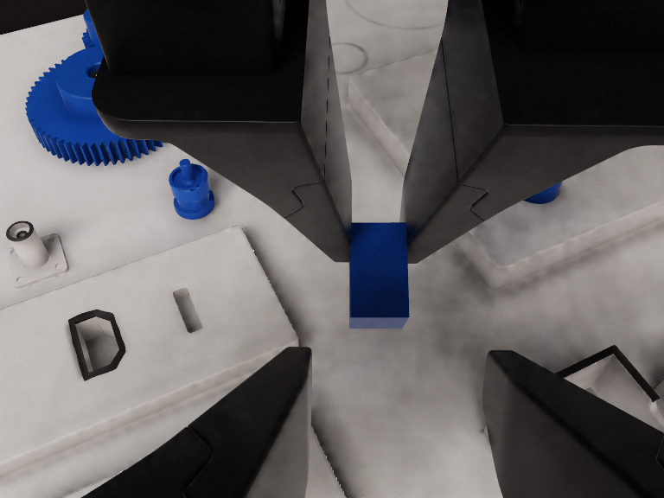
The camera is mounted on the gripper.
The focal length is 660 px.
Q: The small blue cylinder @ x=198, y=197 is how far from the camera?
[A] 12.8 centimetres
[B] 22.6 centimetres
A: [B]
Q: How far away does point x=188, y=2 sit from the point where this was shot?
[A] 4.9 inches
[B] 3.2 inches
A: [B]
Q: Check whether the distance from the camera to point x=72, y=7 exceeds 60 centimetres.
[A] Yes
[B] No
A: [B]
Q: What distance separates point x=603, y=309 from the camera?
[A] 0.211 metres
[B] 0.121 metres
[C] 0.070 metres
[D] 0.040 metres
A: [A]
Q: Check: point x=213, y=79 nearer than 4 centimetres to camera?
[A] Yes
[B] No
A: [B]
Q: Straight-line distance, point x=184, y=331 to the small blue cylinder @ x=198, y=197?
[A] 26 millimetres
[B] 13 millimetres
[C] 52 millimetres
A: [C]
